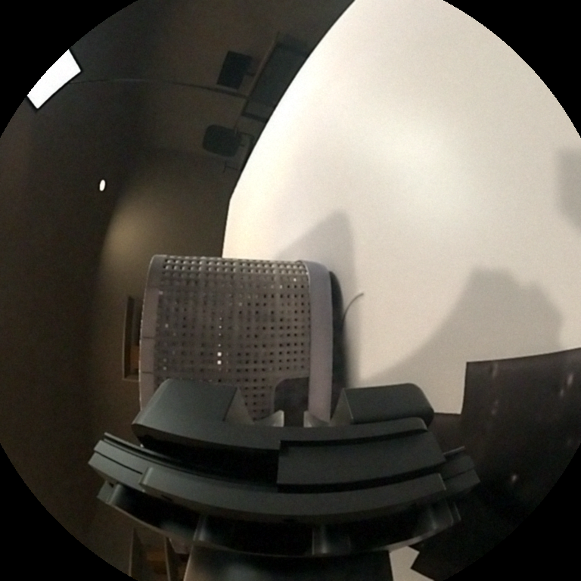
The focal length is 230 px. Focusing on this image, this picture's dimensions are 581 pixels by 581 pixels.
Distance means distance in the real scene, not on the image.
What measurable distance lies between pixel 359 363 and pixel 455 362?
67 mm

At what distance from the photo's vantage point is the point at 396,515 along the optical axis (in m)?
0.022

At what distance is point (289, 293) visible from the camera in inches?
6.00

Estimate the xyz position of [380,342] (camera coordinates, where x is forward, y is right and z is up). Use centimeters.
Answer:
(12.5, 5.3, -3.1)

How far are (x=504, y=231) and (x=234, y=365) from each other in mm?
157

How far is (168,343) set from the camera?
117 mm

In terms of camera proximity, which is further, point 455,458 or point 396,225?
point 396,225

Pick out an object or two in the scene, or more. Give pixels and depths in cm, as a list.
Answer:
- container (228, 281): 13.9 cm

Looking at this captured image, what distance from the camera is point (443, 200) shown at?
9.1 cm

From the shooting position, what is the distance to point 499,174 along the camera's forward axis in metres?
0.061

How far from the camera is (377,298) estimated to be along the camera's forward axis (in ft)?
0.432

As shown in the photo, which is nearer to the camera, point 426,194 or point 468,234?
point 468,234

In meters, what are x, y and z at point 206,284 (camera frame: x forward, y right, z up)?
(0.240, -0.094, 0.006)

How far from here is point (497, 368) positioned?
2.38 inches

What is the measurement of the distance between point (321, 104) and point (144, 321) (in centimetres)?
31.0

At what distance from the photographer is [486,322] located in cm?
6.9

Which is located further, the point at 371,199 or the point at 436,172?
the point at 371,199

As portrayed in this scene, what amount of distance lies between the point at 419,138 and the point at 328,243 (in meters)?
0.111
